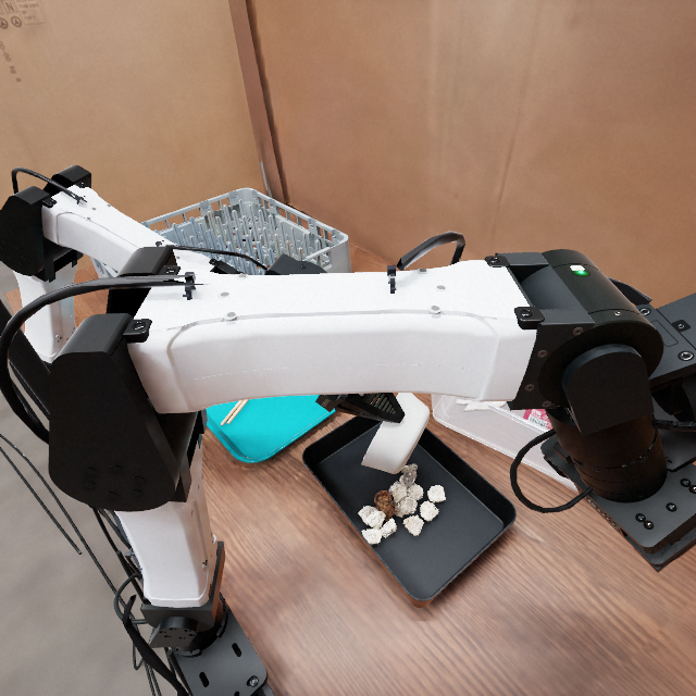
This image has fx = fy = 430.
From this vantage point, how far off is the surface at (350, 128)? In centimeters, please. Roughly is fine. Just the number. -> 102
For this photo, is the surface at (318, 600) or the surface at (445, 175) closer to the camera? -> surface at (318, 600)
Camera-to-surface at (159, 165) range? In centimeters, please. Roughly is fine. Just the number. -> 121
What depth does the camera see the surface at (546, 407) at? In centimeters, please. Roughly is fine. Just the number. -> 22
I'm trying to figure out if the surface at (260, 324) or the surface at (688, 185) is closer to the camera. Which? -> surface at (260, 324)
